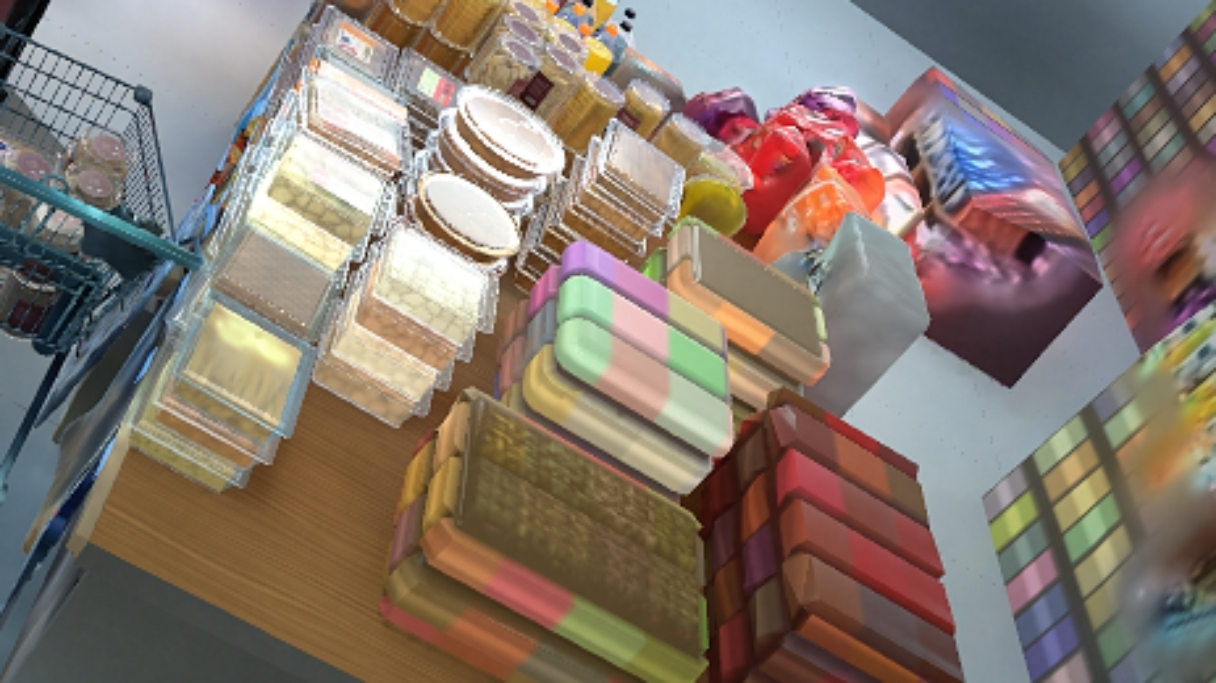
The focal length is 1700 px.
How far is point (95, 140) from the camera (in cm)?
328.7
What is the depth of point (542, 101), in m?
3.873
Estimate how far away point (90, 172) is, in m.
3.222
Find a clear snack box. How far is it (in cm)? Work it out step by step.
Location: (342, 106)
Opposite edges: (299, 92), (409, 155)
Apparent size = sqrt((409 - 299)**2 + (155 - 92)**2) = 127 px
True size ~ 22.8 cm
Distance from the camera = focal length * true size / apparent size = 1700 * 22.8 / 127 = 305.2 cm
